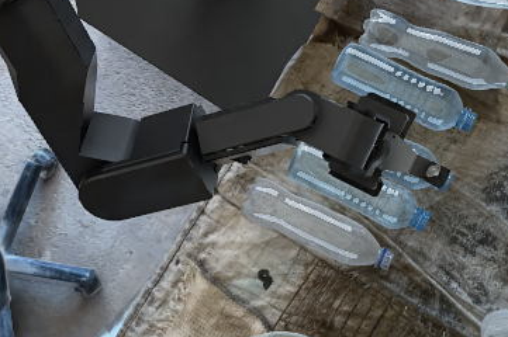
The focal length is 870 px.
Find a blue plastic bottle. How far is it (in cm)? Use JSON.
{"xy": [441, 108], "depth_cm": 115.9}
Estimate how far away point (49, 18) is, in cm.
95.6
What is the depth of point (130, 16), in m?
1.970
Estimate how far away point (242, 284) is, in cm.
127.8
